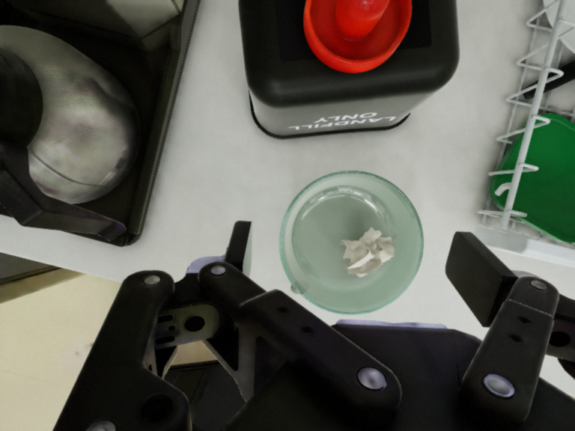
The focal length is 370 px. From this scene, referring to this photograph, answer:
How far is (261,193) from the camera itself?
0.444m

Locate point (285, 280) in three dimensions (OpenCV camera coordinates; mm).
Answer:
(-2, 79, 449)

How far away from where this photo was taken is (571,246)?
347 millimetres

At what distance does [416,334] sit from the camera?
0.095 m

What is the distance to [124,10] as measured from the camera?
341 millimetres

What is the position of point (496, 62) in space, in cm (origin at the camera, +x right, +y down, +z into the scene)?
(24.7, -18.1, 43.6)

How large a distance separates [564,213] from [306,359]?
0.471m

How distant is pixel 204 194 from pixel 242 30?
0.685 ft

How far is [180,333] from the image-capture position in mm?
109

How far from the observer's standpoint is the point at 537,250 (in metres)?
0.314

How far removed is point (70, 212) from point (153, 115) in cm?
16.9

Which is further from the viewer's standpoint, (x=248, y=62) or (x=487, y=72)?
(x=487, y=72)

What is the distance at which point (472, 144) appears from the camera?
0.441 m

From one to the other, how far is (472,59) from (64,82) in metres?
0.432

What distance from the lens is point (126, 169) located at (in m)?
0.415

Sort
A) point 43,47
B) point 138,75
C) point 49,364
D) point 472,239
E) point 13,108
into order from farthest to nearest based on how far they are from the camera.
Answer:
point 49,364
point 138,75
point 43,47
point 13,108
point 472,239

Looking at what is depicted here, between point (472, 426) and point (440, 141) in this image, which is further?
point (440, 141)

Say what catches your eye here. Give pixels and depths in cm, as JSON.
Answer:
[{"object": "steel coffee carafe", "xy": [88, 127], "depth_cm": 32.9}, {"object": "white wire dish rack", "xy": [545, 251], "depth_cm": 31.4}, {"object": "crumpled white paper", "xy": [373, 255], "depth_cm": 39.2}]
